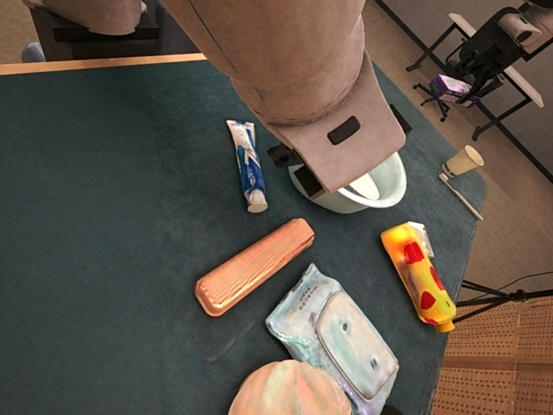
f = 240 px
I need the actual distance from the white paper cup near (460, 160) to the spot at pixel (289, 393), not the on-screen one. around 0.824 meters
Depth reading at the spot at pixel (172, 201)? around 0.341 meters
what is the distance from camera to the purple toothpaste box near (445, 85) minus the distance to the pink toothbrush case near (208, 292) around 0.410 meters
Give me the depth of the white paper cup near (460, 160). around 0.749 meters
The spot at pixel (270, 107) closer than 0.08 meters to the lens? Write 1 for yes and 0 for no. 0
Could you estimate how far the spot at pixel (198, 189) is from the camera? around 0.368 meters
Could you figure out which of the spot at pixel (289, 393) and the spot at pixel (218, 194) is farther away? the spot at pixel (218, 194)
How far away does the spot at pixel (334, 147) sit from the point where this was shot? around 0.165 meters
